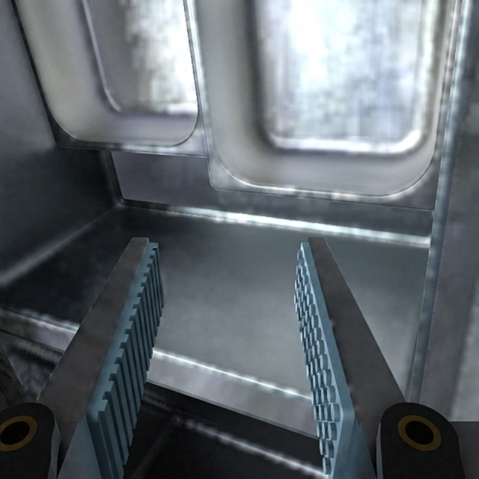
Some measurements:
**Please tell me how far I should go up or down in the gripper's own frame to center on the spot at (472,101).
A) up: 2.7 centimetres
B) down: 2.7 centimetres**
A

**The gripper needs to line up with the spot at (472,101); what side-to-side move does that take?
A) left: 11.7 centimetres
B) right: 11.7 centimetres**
B

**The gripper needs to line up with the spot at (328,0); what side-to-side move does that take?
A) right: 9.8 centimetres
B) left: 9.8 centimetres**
A

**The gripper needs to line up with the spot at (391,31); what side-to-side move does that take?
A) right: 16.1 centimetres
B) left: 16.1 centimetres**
A

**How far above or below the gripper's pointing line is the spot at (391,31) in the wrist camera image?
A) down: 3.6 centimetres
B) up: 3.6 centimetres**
B

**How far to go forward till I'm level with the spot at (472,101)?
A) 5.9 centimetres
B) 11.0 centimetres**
B

